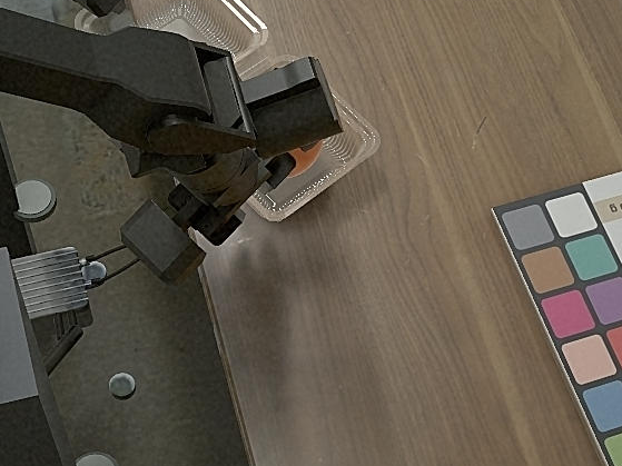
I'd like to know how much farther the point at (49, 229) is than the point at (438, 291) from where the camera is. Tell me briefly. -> Approximately 1.02 m.
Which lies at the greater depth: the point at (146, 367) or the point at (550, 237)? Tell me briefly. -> The point at (146, 367) is farther.
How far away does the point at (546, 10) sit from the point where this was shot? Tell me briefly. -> 1.36 m, roughly.
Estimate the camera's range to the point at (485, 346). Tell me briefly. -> It's roughly 1.18 m from the lens.
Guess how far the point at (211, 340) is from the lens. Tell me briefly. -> I'd estimate 2.14 m.
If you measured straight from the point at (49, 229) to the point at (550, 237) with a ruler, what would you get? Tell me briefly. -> Roughly 1.17 m in a straight line.
